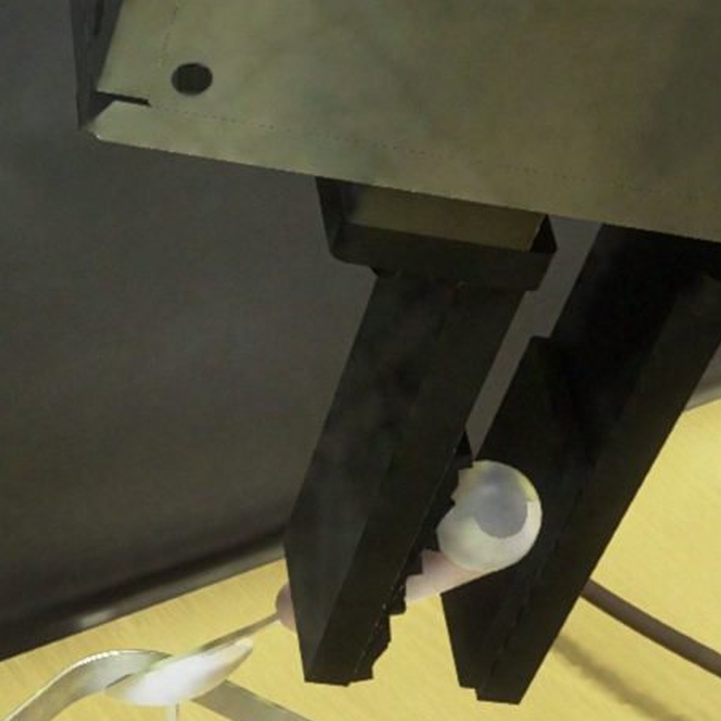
The camera sees the dark power cord near x=705, y=654 at a depth of 69 cm.
From where the picture was taken, point x=350, y=528 is about 36 cm away.
The range from the camera to point x=197, y=119 is 30 cm.
Between point x=133, y=37 and point x=689, y=336, the greater distance from the camera belongs to point x=689, y=336.
From the lens, point x=680, y=384 is about 35 cm away.
The image puts point x=683, y=354 at a depth of 34 cm.
Measured in 3D, the distance from point x=624, y=170 to the dark power cord near x=705, y=654 is 39 cm.
In camera coordinates, point x=624, y=170 has a depth of 31 cm.
